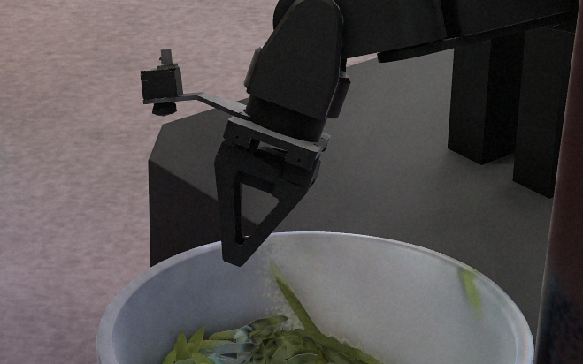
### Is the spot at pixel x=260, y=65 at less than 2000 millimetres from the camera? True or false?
true

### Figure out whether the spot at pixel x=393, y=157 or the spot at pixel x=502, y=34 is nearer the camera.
spot at pixel x=502, y=34

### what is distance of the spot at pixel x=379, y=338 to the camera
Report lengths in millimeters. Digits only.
1361

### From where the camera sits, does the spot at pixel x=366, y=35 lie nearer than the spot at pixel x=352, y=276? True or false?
true

